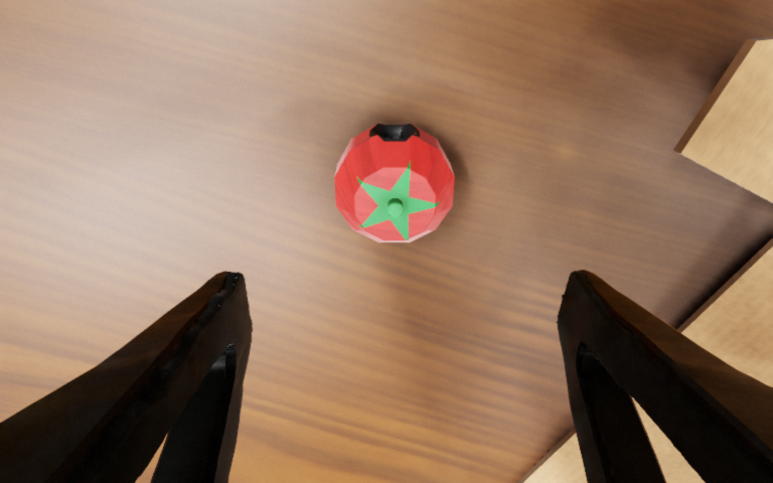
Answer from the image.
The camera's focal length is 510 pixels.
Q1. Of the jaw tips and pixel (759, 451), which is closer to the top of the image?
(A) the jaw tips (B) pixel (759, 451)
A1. A

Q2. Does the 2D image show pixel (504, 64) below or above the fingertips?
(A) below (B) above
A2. B

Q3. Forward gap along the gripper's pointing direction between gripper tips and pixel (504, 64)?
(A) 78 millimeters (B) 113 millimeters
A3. A

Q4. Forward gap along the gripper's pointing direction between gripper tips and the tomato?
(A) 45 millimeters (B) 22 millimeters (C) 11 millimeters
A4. A

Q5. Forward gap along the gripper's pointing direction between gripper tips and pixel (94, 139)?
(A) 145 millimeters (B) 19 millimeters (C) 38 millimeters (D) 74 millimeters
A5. D

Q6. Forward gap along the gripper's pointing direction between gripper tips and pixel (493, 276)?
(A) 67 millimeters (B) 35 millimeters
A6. A

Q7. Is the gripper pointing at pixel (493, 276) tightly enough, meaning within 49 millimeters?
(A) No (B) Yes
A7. A

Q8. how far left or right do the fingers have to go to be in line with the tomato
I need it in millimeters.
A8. Left by 6 millimeters.

